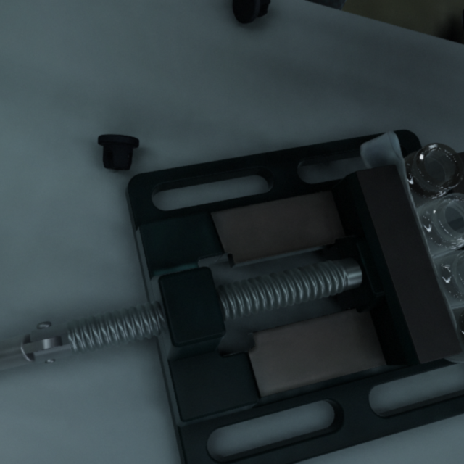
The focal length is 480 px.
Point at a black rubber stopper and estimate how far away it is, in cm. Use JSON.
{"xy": [112, 149], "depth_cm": 21.6}
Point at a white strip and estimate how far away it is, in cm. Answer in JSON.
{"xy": [384, 155], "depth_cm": 20.2}
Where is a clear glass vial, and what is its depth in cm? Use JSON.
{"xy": [462, 220], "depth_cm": 19.5}
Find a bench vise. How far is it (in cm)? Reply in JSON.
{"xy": [341, 213], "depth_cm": 20.6}
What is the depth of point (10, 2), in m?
0.25
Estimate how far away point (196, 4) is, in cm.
26.1
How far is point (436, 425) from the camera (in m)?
0.21
